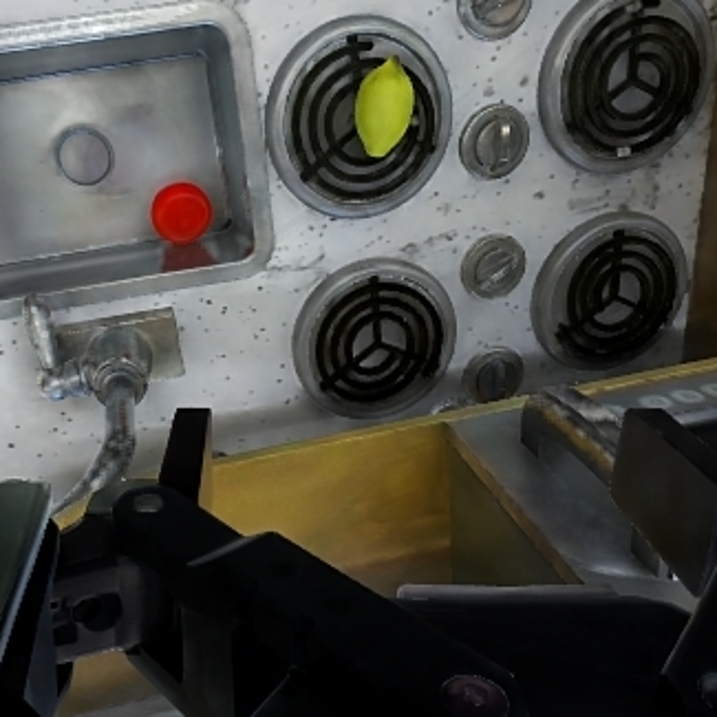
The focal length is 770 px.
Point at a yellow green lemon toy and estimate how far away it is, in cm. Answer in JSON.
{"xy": [391, 100], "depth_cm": 49.3}
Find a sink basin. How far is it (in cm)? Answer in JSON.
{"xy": [73, 98], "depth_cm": 56.4}
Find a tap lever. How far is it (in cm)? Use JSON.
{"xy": [40, 334], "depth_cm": 52.9}
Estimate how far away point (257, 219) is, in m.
0.559
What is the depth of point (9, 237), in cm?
59.7
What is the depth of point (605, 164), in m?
0.579
